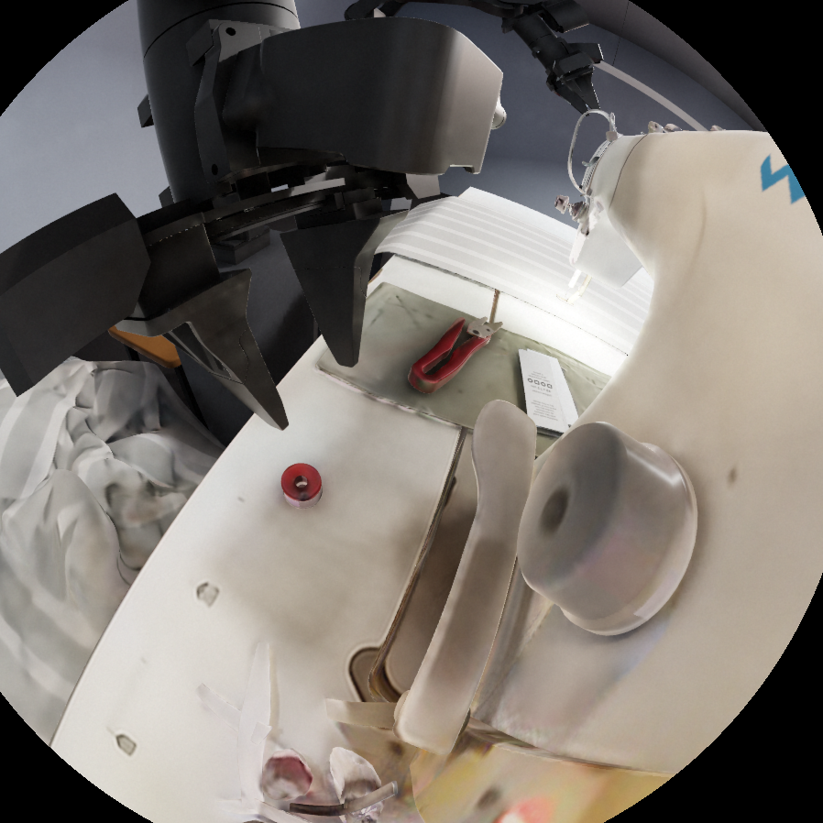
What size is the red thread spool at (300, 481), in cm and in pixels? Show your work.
Real span: about 2.3 cm
Opposite edges: (298, 462), (305, 508)
Span in the image = sqrt((305 - 298)^2 + (508 - 462)^2) = 47 px
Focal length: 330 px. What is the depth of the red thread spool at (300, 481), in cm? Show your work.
Distance = focal length * real span / span in the image = 330 * 2.3 / 47 = 16.1 cm
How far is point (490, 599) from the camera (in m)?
0.080
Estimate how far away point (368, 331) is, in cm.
24.2
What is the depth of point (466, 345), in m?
0.236
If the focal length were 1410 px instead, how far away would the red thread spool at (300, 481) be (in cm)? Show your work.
Distance = focal length * real span / span in the image = 1410 * 2.3 / 47 = 69.0 cm
